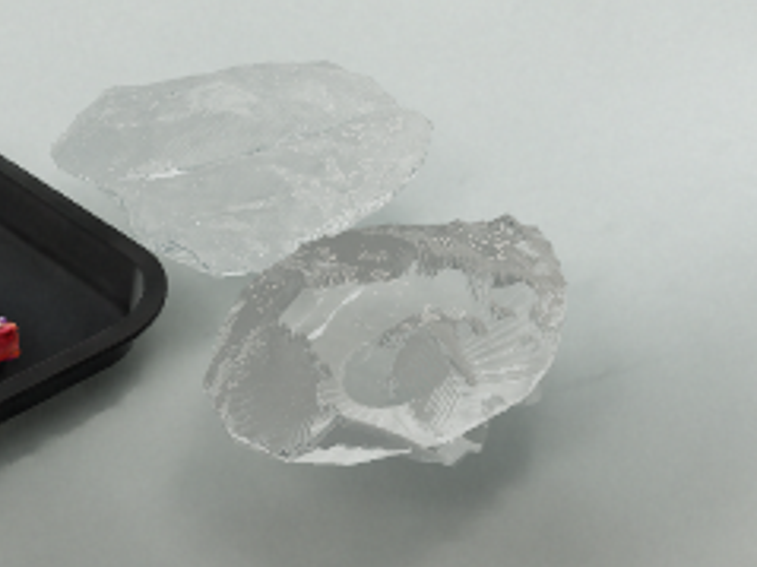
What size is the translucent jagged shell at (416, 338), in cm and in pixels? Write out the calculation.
Actual span ≈ 13.9 cm
Edge pixels: (216, 338), (559, 338)
Apparent span = 559 - 216 = 343 px
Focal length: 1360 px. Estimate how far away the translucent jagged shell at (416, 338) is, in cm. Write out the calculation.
Distance from the camera = focal length · actual span / apparent span = 1360 · 13.9 / 343 = 55.1 cm
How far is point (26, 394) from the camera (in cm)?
53.8
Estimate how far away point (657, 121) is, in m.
0.790
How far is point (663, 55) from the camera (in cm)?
86.3
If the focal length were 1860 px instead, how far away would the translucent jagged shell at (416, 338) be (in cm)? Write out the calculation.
Distance from the camera = focal length · actual span / apparent span = 1860 · 13.9 / 343 = 75.4 cm
